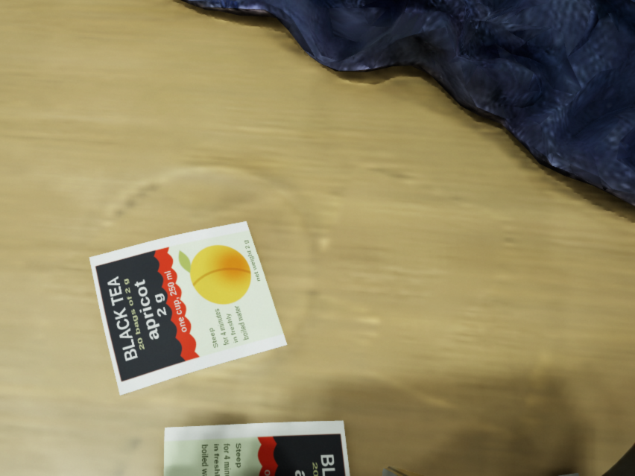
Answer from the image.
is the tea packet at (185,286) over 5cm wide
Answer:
yes
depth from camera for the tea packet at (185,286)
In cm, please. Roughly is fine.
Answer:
about 22cm
